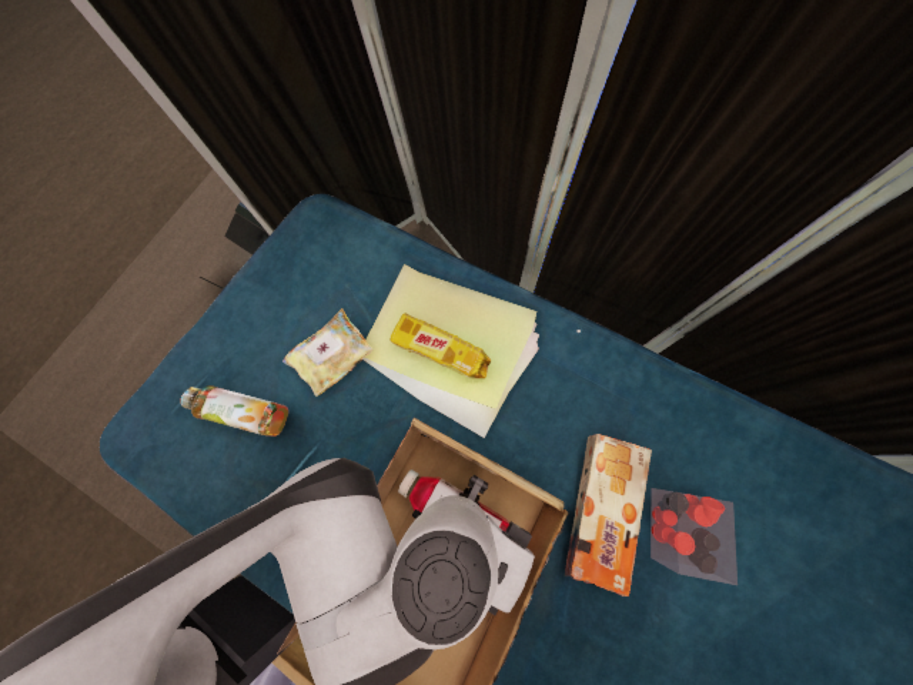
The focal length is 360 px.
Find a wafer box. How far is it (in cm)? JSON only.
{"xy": [616, 533], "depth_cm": 55.3}
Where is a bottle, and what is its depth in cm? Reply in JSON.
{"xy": [223, 406], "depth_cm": 63.5}
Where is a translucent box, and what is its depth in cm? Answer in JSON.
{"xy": [701, 548], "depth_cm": 51.3}
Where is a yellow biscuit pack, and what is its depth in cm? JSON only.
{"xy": [430, 334], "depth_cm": 66.1}
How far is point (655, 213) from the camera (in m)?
0.774
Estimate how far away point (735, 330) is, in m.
0.939
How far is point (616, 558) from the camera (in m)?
0.542
